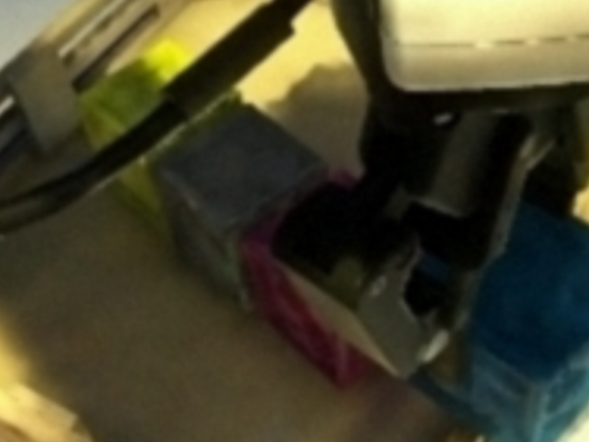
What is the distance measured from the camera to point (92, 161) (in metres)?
0.16

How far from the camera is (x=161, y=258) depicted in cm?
47.7

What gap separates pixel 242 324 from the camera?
44.9 centimetres

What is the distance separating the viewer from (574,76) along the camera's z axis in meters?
0.13

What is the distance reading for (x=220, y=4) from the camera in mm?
589

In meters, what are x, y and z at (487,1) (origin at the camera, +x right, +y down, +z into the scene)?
(0.023, -0.026, 0.123)

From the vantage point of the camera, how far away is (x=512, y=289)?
0.990 ft

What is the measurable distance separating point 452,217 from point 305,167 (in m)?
0.17

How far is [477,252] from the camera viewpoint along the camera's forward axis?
0.26 meters

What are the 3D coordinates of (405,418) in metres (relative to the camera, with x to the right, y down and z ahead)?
(0.044, 0.078, 0.410)

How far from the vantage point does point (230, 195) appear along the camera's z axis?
425 mm

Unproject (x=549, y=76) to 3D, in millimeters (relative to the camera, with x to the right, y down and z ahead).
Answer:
(32, -18, 131)

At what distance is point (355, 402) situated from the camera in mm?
417
